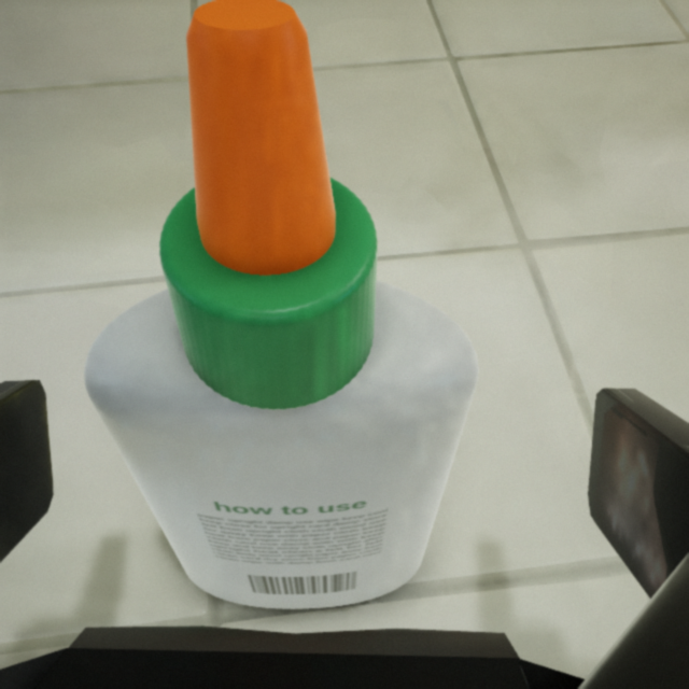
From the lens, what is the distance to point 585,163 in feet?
0.874

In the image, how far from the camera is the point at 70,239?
241 mm

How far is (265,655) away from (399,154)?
0.793 feet

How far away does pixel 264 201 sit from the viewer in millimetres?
71

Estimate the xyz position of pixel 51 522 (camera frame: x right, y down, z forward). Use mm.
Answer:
(-77, 47, 184)

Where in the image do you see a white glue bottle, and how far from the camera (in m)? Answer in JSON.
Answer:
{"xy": [248, 455], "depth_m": 0.102}

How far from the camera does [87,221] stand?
0.246m

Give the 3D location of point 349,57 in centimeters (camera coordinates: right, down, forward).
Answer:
(0.2, -12.5, 30.3)

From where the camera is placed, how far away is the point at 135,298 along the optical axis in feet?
0.745

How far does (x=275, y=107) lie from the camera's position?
2.51 inches

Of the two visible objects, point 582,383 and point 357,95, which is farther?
point 357,95

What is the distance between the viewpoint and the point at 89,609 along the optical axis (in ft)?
0.564

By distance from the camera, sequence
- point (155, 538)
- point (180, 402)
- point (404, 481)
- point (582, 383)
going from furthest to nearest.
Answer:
point (582, 383), point (155, 538), point (404, 481), point (180, 402)

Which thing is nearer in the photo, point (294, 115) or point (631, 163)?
point (294, 115)

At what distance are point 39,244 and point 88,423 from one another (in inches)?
2.98

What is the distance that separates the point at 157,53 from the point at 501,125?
15.1cm

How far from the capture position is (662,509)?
0.086m
